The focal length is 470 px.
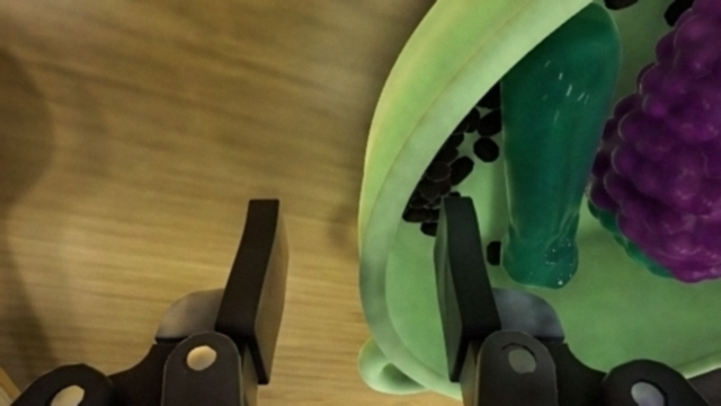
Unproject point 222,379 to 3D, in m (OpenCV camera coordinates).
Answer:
(-0.022, 0.028, 0.074)

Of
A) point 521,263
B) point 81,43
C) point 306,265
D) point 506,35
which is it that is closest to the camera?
point 506,35

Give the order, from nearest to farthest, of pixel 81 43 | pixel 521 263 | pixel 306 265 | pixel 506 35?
pixel 506 35, pixel 81 43, pixel 521 263, pixel 306 265

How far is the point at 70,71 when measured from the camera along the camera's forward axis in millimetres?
118

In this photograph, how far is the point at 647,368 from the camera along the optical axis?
0.07 m

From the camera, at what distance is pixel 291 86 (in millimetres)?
129

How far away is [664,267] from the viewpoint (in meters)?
0.13

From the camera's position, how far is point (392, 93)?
0.10 metres

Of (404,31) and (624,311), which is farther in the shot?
(624,311)

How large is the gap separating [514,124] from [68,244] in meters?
0.14

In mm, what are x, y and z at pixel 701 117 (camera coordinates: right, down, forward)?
(80, -20, 110)

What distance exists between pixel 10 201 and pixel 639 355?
21.2cm

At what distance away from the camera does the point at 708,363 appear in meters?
0.15

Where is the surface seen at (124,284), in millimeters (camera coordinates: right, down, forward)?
(-86, 30, 171)

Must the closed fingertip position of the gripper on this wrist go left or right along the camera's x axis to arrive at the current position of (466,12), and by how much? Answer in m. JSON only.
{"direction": "right", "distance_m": 0.018}

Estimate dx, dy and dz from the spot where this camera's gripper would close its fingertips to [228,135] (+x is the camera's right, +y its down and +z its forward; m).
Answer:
(-0.039, -0.025, 0.017)

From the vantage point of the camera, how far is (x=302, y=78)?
128mm

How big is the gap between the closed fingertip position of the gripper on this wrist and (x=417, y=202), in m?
0.03

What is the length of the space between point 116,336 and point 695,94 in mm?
211

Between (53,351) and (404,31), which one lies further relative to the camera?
(53,351)

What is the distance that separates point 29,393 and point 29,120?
0.270ft

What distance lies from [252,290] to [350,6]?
0.07 m

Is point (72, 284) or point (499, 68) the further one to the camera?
point (72, 284)

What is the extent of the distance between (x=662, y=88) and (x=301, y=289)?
137 mm

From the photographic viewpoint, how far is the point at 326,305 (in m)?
0.20

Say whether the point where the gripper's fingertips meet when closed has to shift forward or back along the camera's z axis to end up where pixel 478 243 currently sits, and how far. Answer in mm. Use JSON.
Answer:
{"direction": "back", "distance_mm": 21}

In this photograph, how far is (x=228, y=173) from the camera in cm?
14.5
